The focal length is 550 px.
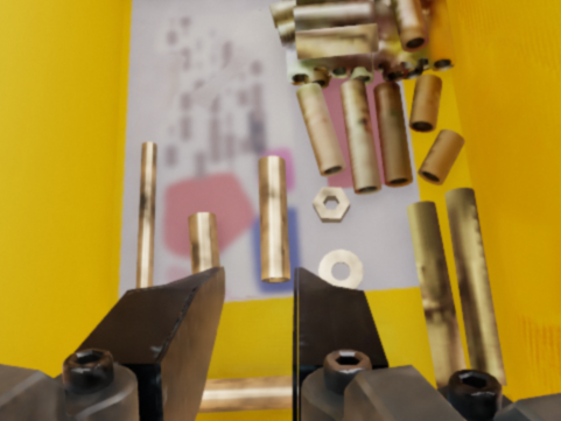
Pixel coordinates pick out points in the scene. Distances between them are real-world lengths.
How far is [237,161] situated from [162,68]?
1.78 inches

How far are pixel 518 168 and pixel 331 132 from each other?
5.8 cm

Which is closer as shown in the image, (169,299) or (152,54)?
(169,299)

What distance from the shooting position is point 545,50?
109 millimetres

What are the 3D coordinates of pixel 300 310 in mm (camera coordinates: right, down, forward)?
(3, 15, 84)

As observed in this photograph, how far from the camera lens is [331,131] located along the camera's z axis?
16.6 centimetres

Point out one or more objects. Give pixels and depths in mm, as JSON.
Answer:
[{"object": "gold sleeve", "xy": [274, 260], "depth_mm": 155}, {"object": "short gold collar", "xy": [200, 225], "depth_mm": 160}, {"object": "metal sleeve", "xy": [352, 118], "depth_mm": 166}]

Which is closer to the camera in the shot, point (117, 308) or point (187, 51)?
point (117, 308)

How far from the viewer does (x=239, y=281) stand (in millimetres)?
163

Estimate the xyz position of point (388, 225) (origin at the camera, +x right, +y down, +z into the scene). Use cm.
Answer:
(3.2, 0.5, 16.3)

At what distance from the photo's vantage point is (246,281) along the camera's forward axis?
16.2cm

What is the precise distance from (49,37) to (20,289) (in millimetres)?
67

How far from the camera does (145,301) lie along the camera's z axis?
8.9 cm

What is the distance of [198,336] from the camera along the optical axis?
0.095 metres

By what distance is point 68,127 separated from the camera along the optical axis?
0.151 metres

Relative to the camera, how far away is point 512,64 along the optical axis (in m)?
0.126

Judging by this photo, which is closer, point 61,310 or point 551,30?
point 551,30

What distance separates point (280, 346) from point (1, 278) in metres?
0.074
